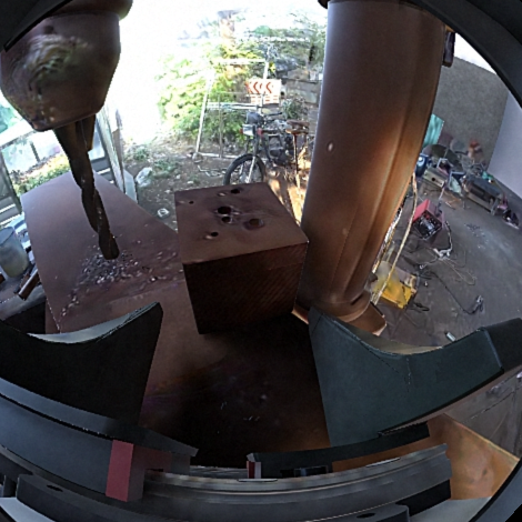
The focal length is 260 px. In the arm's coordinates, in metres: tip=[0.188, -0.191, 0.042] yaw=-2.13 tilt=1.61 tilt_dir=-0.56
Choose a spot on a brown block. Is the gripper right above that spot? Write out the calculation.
Brown block: at (231, 246)
Going straight down, the gripper lands at: (235, 328)
Offset right in the image ≈ 0.000 m
Offset up in the image ≈ 0.009 m
Image right, in the arm's axes = (cos(yaw), sin(yaw)) = (cos(-2.13), sin(-2.13)) = (-0.531, -0.848)
Image up, in the arm's axes = (-sin(yaw), cos(yaw)) = (0.848, -0.531)
Move = offset right × image right + offset up × image up = 0.000 × (-0.531, -0.848) + 0.009 × (0.848, -0.531) = (0.008, -0.005) m
Goal = tip + move = (0.188, -0.191) + (0.008, -0.005) = (0.196, -0.196) m
Distance to move = √(0.008² + (-0.005)²) = 0.009 m
Lined up (within 0.02 m)? 0.009 < 0.02, so yes
